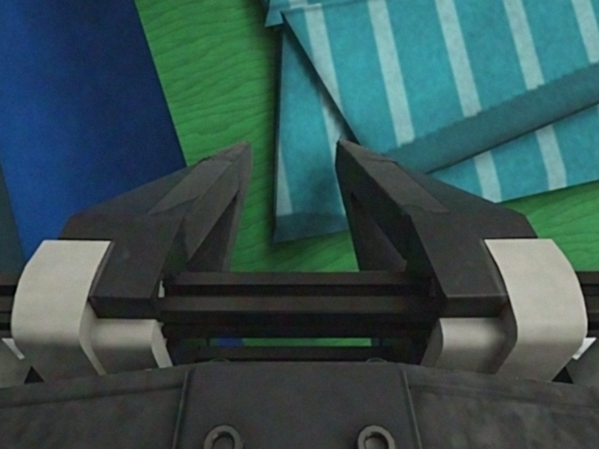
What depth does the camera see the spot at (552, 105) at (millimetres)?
I'd estimate 168 mm.
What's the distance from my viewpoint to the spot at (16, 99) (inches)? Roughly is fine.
The spot at (16, 99) sits about 11 in away.
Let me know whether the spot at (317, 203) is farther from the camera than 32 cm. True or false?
false
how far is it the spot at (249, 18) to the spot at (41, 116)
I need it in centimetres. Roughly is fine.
approx 17 cm
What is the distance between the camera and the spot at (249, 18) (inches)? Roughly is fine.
I'd say 7 in.
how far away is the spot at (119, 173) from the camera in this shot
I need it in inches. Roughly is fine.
The spot at (119, 173) sits about 11 in away.
